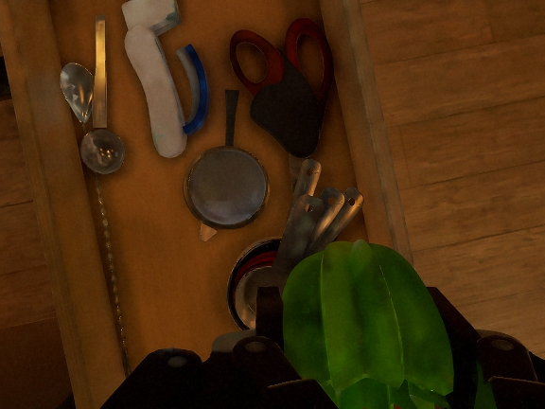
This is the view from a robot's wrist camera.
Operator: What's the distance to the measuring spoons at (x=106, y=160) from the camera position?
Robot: Roughly 17.8 inches.
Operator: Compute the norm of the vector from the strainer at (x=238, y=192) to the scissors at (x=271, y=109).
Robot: About 3.1 inches.
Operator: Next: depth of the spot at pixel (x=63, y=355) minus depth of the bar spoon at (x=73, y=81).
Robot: Roughly 5.7 inches.
